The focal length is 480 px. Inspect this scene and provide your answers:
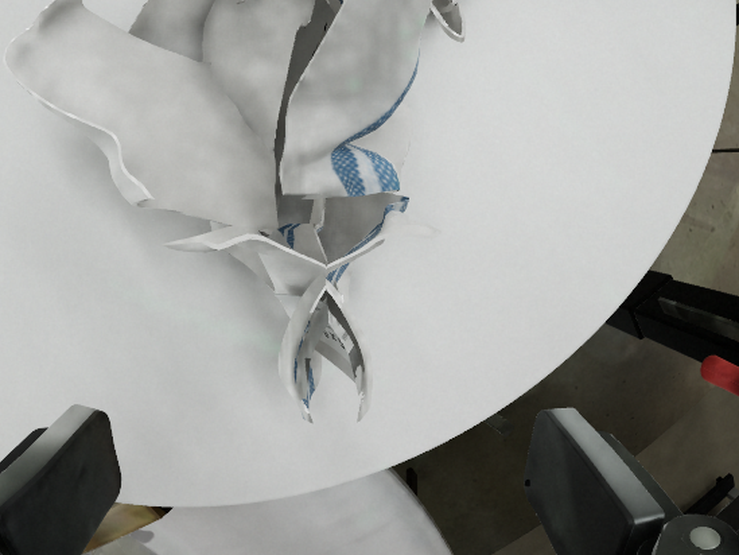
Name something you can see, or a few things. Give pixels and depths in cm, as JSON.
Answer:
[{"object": "white cloth", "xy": [213, 55], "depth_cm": 20.1}]

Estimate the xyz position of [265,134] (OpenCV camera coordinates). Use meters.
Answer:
(-0.045, -0.062, 0.199)

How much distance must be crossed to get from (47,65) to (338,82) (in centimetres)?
13.0

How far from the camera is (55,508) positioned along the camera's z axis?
5.9 centimetres

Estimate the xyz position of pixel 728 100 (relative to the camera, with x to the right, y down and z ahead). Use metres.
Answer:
(0.962, -0.453, 0.962)

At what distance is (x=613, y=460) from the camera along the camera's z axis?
0.07 metres

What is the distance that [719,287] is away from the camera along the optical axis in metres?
1.03

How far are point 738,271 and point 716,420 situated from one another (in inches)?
16.87

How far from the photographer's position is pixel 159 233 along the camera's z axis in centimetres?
23.4

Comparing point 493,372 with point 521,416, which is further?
point 521,416

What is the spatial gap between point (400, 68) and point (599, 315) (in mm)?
214

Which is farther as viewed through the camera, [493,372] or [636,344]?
[636,344]

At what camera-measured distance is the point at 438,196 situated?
24.3cm

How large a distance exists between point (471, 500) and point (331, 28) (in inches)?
45.93

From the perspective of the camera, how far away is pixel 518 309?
25.5cm

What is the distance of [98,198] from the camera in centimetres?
22.9

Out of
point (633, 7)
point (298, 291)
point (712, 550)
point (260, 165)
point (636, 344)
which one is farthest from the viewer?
point (636, 344)

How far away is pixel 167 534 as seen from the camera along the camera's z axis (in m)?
0.58
